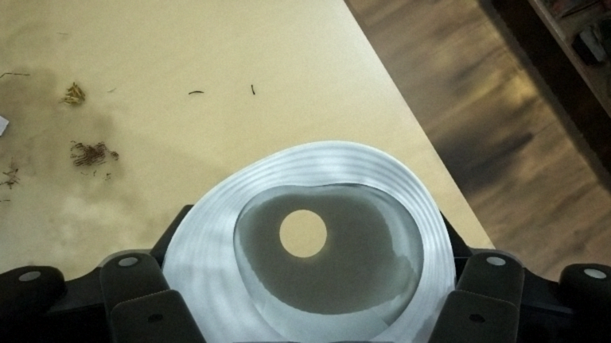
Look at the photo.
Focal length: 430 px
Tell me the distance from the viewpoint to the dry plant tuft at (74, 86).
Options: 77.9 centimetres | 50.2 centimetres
50.2 centimetres
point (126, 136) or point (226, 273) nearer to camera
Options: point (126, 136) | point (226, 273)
point (226, 273)
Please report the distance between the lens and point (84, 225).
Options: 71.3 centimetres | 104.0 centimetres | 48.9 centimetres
48.9 centimetres
